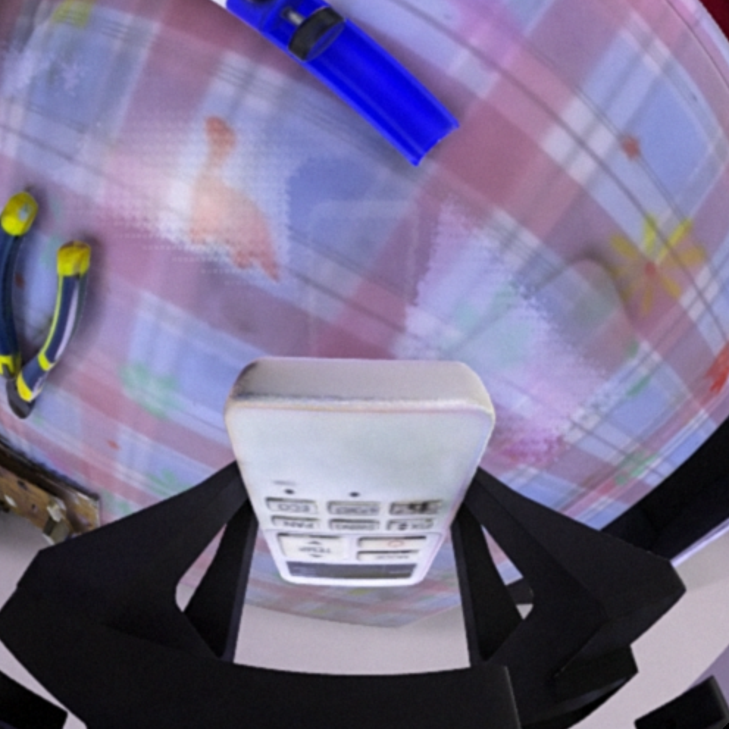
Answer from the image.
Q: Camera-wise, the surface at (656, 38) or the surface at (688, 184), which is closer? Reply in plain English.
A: The surface at (656, 38), I think.
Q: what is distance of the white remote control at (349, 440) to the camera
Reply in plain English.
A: The camera is 7.8 cm from the white remote control at (349, 440).
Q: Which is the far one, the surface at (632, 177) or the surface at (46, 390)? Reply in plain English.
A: The surface at (46, 390) is further.
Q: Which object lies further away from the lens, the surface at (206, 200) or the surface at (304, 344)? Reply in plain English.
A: The surface at (304, 344) lies farther out.
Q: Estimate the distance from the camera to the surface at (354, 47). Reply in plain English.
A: It's about 8.0 cm away.
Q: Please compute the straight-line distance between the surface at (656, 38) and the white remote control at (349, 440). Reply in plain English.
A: ~17.3 cm
